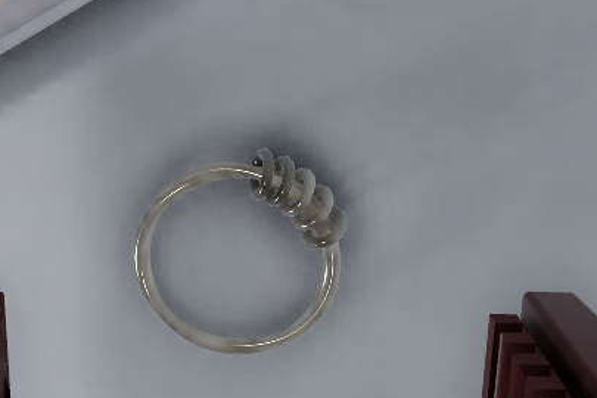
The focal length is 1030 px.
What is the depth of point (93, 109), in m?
0.112
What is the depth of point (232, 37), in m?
0.109
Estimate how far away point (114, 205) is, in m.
0.115
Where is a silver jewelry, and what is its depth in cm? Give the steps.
Pixel: (267, 182)
Endpoints: (172, 180), (315, 323)
Size in pixels = √((315 − 172)² + (323 − 180)²) = 202 px
Physical size ≈ 2.2 cm
Distance = focal length × physical size ÷ size in pixels = 1030 × 2.2 ÷ 202 = 11.2 cm
